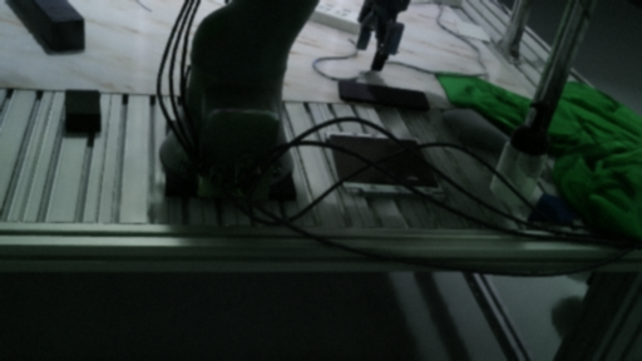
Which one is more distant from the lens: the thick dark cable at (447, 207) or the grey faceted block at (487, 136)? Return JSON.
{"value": "grey faceted block"}
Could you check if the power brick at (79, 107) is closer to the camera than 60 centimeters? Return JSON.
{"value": false}
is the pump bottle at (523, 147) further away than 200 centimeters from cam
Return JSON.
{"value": false}
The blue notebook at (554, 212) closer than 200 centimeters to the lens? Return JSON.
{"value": true}
